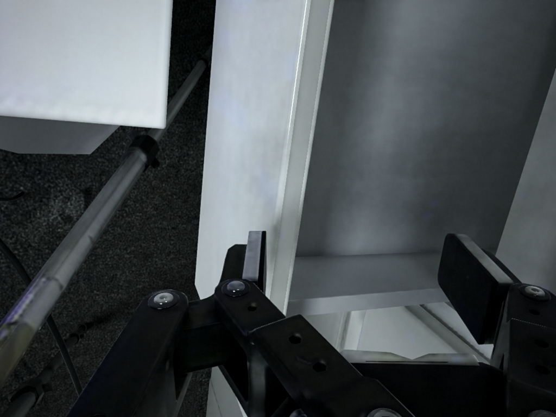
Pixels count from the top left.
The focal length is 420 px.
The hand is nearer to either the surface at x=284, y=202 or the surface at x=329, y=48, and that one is the surface at x=284, y=202.
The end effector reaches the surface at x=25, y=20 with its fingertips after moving 16.4 cm left, 8.6 cm up and 10.3 cm forward.
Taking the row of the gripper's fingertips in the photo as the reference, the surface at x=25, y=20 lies above it.
